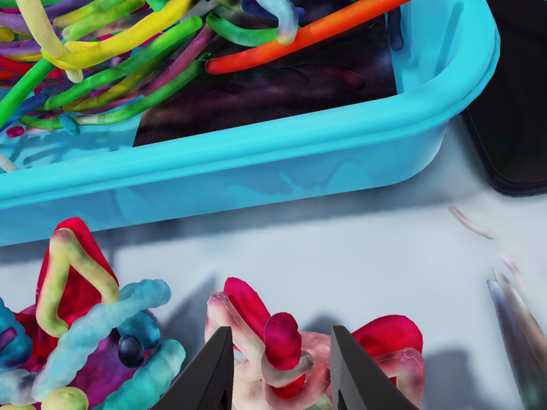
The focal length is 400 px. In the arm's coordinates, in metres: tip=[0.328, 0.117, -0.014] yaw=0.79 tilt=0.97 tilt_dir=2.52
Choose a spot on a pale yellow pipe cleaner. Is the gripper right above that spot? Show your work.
Pale yellow pipe cleaner: pixel (48, 37)
Going straight down, the gripper lands at: (293, 352)
Gap right in the picture ≈ -0.083 m
Gap up in the picture ≈ 0.111 m
Picture right, in the arm's axes = (cos(yaw), sin(yaw)) = (cos(0.79), sin(0.79)) = (0.704, 0.710)
Picture up, in the arm's axes = (-sin(yaw), cos(yaw)) = (-0.710, 0.704)
Move = gap right × picture right + gap up × picture up = -0.083 × (0.704, 0.710) + 0.111 × (-0.710, 0.704) = (-0.137, 0.019) m
Target = tip + move = (0.328, 0.117) + (-0.137, 0.019) = (0.191, 0.136) m
Distance to move = √((-0.137)² + 0.019²) = 0.138 m
Lined up (within 0.02 m)? 0.138 ≥ 0.02, so no
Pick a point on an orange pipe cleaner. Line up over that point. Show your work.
Orange pipe cleaner: pixel (370, 8)
Going straight down, the gripper lands at: (293, 352)
Gap right in the picture ≈ 0.037 m
Gap up in the picture ≈ 0.114 m
Picture right, in the arm's axes = (cos(yaw), sin(yaw)) = (cos(0.79), sin(0.79)) = (0.704, 0.710)
Picture up, in the arm's axes = (-sin(yaw), cos(yaw)) = (-0.710, 0.704)
Move = gap right × picture right + gap up × picture up = 0.037 × (0.704, 0.710) + 0.114 × (-0.710, 0.704) = (-0.055, 0.107) m
Target = tip + move = (0.328, 0.117) + (-0.055, 0.107) = (0.273, 0.224) m
Distance to move = √((-0.055)² + 0.107²) = 0.120 m
Lined up before moving (within 0.02 m)? 0.120 ≥ 0.02, so no
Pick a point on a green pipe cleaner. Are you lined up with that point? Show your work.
Green pipe cleaner: pixel (11, 101)
Going straight down, the gripper lands at: (293, 352)
Gap right in the picture ≈ -0.124 m
Gap up in the picture ≈ 0.109 m
Picture right, in the arm's axes = (cos(yaw), sin(yaw)) = (cos(0.79), sin(0.79)) = (0.704, 0.710)
Picture up, in the arm's axes = (-sin(yaw), cos(yaw)) = (-0.710, 0.704)
Move = gap right × picture right + gap up × picture up = -0.124 × (0.704, 0.710) + 0.109 × (-0.710, 0.704) = (-0.165, -0.011) m
Target = tip + move = (0.328, 0.117) + (-0.165, -0.011) = (0.163, 0.106) m
Distance to move = √((-0.165)² + (-0.011)²) = 0.165 m
Lined up (within 0.02 m)? 0.165 ≥ 0.02, so no
